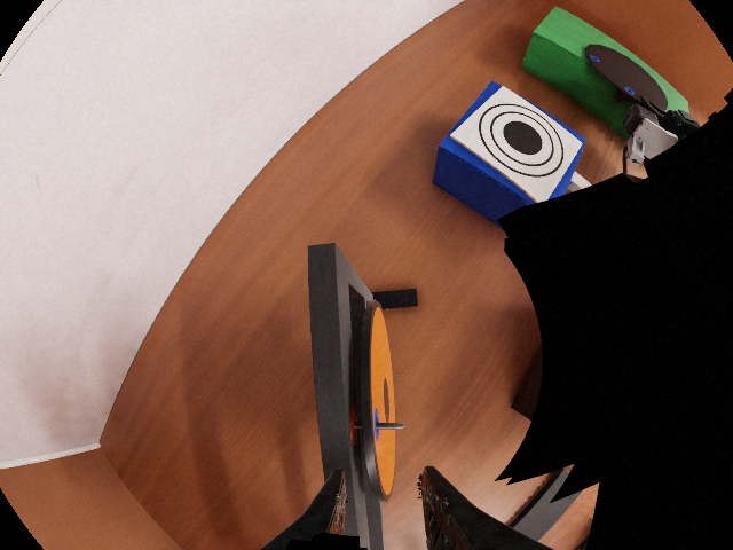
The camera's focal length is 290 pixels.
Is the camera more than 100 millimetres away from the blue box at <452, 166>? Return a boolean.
true
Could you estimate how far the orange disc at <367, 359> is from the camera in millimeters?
I'd estimate 138 millimetres.
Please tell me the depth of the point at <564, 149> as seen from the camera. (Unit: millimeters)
The camera is 256 millimetres from the point at <564, 149>.
